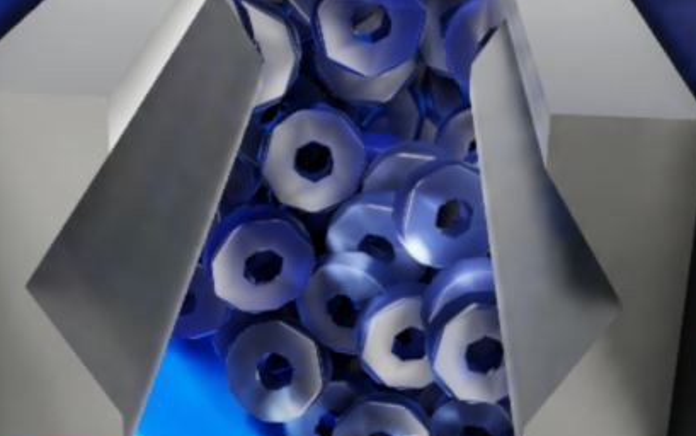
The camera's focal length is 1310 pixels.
depth of pixel 319,244 (mm)	190
depth of pixel 460,307 (mm)	167
depth of pixel 684,351 (mm)	64
depth of pixel 55,273 (mm)	69
depth of pixel 225,431 (mm)	187
depth of pixel 101,145 (mm)	63
